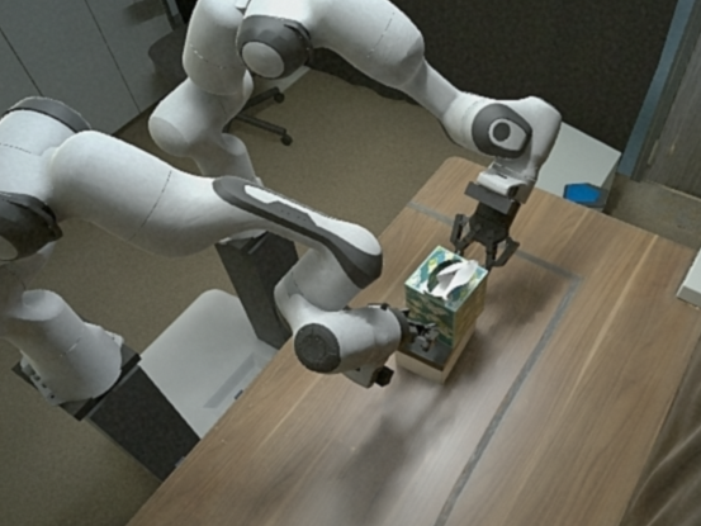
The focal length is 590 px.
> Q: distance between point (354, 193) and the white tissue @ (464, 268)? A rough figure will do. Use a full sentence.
The white tissue @ (464, 268) lies at a distance from point (354, 193) of about 6 feet.
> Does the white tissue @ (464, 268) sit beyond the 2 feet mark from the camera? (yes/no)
yes
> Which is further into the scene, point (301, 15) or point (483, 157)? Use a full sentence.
Of the pair point (301, 15) and point (483, 157), the one farther out is point (483, 157).
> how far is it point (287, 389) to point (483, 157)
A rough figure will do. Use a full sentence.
Point (483, 157) lies at a distance from point (287, 389) of about 7 feet.
